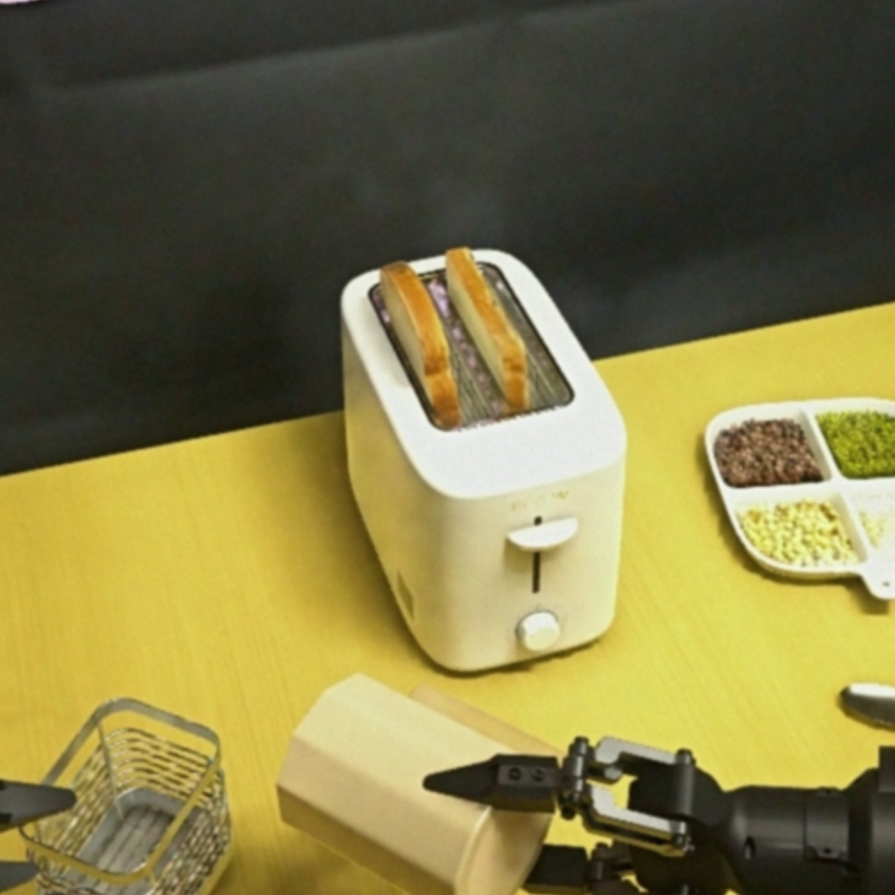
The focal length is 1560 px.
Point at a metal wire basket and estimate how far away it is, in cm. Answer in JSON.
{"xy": [155, 869], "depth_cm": 88.1}
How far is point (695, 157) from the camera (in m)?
1.32
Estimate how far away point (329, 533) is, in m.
1.08
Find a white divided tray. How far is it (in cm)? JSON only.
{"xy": [881, 585], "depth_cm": 100.1}
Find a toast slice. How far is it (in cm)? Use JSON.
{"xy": [402, 295], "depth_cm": 91.8}
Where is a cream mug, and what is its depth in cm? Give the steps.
Position in the image: (375, 798)
Opposite edges: (295, 730), (539, 852)
Size in the image = √((539 − 295)² + (852 − 730)²) = 273 px
Physical size ≈ 12.6 cm
Distance = focal length × physical size ÷ size in the image = 1560 × 12.6 ÷ 273 = 72.0 cm
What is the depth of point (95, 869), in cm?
76.9
